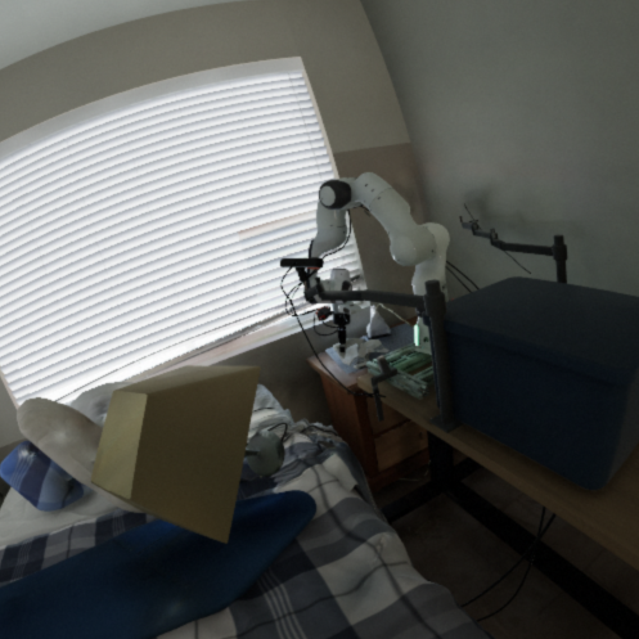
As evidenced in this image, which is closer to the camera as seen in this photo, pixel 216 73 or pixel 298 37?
pixel 216 73

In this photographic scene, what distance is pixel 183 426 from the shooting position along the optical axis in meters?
0.62

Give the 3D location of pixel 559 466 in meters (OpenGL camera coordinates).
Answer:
(0.468, -0.257, -0.591)

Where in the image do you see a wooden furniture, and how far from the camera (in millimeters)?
[390,454], 1593 millimeters

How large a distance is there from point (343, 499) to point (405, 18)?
2061 mm

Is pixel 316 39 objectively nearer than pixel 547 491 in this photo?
No

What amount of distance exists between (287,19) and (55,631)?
2.46 m

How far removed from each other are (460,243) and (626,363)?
1497 millimetres

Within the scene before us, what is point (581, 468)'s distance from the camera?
54.3 centimetres

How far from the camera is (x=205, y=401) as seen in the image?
654 millimetres

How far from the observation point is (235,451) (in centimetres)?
68.9

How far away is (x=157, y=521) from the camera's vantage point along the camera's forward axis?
793mm

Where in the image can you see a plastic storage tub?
(544, 392)

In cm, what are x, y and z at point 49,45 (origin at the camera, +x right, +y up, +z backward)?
(-113.6, 130.8, -110.7)

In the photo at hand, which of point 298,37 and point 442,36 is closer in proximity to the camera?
point 442,36

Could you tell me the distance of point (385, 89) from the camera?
5.885ft

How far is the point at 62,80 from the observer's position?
1.19 metres

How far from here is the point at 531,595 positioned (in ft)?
3.01

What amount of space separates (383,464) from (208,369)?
1.11 metres
